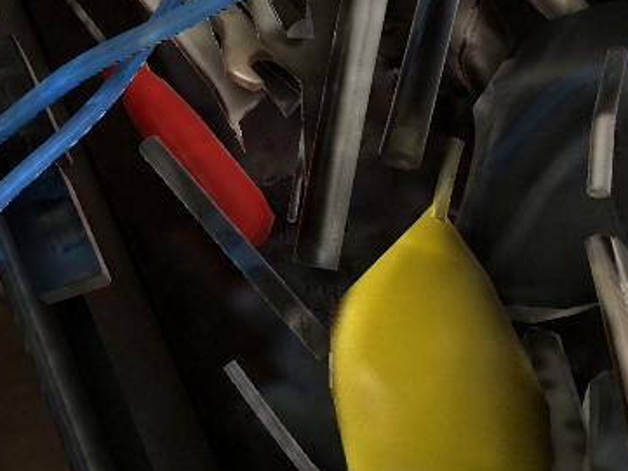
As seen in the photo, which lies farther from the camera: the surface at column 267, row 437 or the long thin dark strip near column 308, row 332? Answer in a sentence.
The surface at column 267, row 437, it's more distant.
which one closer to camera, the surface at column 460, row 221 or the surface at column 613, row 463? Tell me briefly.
Should be the surface at column 613, row 463.
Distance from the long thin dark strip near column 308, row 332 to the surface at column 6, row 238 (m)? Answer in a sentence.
They're about 0.058 m apart.
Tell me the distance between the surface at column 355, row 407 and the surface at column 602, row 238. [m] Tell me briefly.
Roughly 0.055 m in a straight line.
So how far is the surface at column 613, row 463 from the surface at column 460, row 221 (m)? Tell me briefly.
About 0.059 m.
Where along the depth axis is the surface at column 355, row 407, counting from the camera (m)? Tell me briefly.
Approximately 0.133 m.
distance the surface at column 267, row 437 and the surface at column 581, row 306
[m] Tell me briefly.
Straight line: 0.079 m.
